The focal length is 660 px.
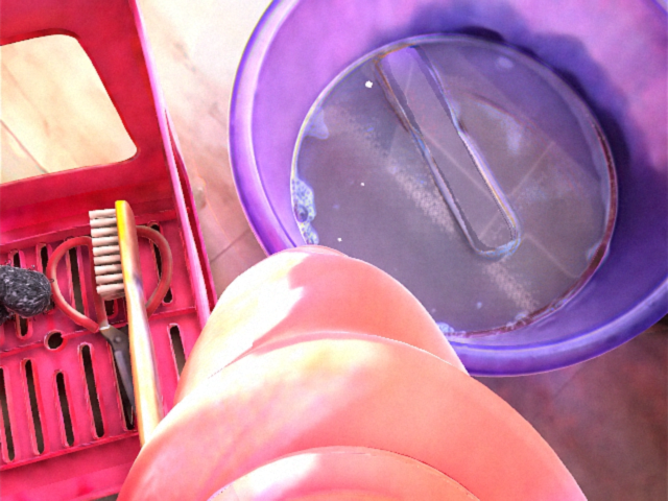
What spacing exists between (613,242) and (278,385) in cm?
54.0

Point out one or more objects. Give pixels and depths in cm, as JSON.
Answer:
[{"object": "scrub brush", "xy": [119, 247], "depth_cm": 54.6}]

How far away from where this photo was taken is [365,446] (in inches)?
4.08

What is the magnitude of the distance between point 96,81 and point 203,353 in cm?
55.8

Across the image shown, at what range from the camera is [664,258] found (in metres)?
0.493

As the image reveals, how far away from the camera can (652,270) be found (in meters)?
0.492

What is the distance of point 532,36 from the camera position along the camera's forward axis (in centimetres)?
62.8

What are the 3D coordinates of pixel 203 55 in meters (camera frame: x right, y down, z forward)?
(-0.133, -0.197, 0.673)

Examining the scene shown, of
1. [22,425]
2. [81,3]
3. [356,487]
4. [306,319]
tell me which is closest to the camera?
[356,487]

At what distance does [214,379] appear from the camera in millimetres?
121

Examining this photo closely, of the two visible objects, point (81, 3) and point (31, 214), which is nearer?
point (81, 3)

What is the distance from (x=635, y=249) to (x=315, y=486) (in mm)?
513

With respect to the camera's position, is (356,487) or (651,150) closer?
(356,487)

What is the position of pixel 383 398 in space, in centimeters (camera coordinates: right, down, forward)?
(0.8, 2.4, 10.9)

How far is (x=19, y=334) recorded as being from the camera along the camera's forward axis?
0.567 meters

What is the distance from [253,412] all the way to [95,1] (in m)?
0.367

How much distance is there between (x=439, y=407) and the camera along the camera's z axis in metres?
0.109

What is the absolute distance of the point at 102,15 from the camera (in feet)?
1.360
